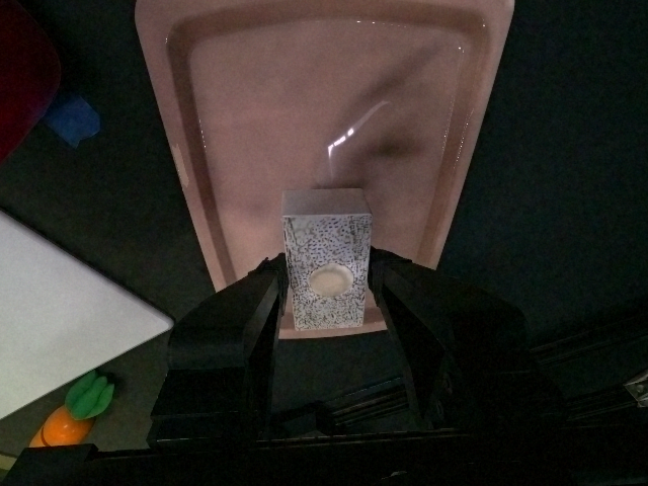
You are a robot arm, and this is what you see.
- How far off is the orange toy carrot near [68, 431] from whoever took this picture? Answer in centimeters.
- 27 cm
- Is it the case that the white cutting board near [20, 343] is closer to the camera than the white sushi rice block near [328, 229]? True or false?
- false
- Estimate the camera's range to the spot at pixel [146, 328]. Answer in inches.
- 9 in
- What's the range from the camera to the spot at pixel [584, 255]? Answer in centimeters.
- 23 cm
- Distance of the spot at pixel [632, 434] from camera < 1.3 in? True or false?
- false
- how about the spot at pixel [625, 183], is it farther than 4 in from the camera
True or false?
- true
